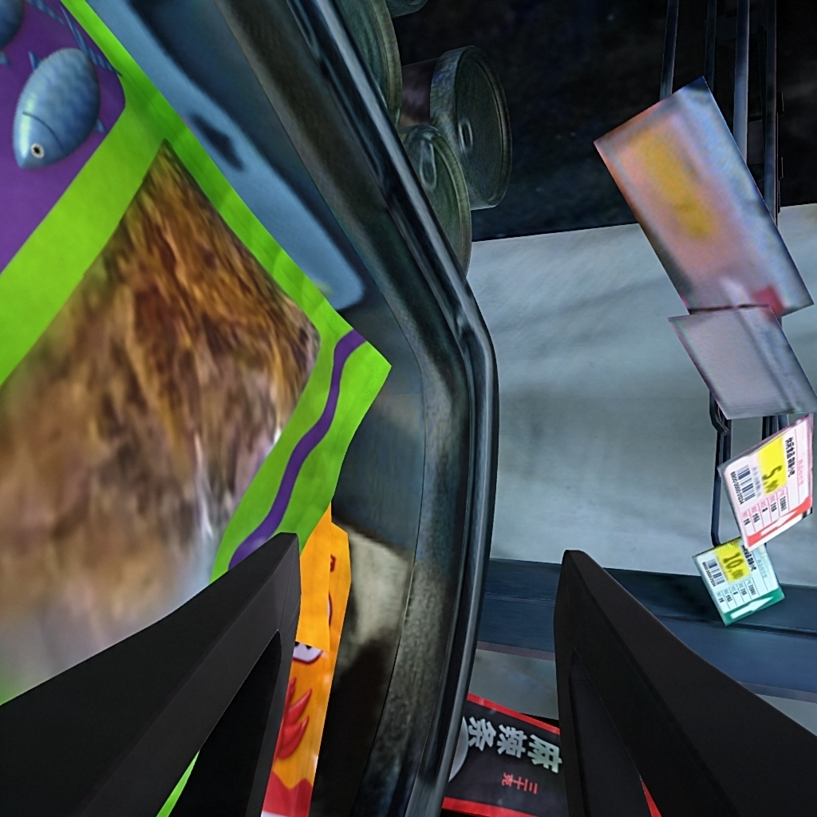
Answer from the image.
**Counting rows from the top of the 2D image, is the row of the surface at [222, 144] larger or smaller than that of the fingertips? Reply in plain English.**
The row number is smaller for the surface at [222, 144].

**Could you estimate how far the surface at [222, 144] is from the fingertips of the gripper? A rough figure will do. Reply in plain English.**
roughly 8 in

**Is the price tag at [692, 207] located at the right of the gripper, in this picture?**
Yes

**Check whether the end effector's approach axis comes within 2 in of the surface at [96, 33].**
No

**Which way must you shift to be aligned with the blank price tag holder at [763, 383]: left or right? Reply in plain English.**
The answer is right.

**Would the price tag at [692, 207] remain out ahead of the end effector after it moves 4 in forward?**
Yes

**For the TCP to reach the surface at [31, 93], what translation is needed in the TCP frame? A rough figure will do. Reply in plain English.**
Move the gripper 4 in to the left, 2 in up and 4 in forward.

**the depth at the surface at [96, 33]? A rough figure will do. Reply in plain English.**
That's 9 in.

